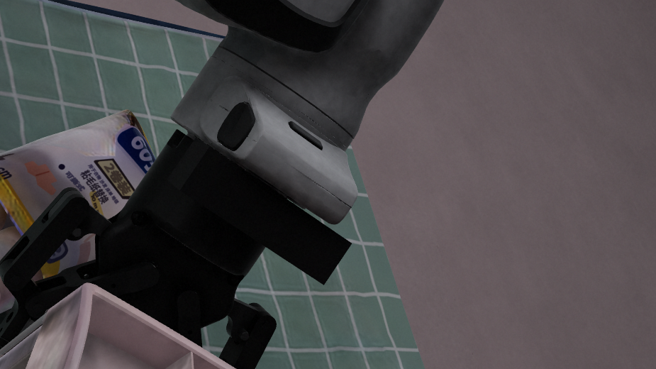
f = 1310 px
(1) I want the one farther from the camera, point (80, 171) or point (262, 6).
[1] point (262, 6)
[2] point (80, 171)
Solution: 2
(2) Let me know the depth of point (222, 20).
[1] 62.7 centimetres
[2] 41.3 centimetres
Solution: 1
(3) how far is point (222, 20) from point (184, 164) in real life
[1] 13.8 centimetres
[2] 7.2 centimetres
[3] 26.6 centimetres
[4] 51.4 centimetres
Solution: 2
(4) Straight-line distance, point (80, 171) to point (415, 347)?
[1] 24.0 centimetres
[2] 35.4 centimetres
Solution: 2
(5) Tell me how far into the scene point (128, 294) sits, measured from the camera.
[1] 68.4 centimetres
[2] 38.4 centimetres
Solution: 1
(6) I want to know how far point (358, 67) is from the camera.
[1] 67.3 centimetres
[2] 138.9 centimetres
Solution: 1
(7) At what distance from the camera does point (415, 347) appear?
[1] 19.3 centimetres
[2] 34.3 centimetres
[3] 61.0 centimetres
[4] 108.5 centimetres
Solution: 4
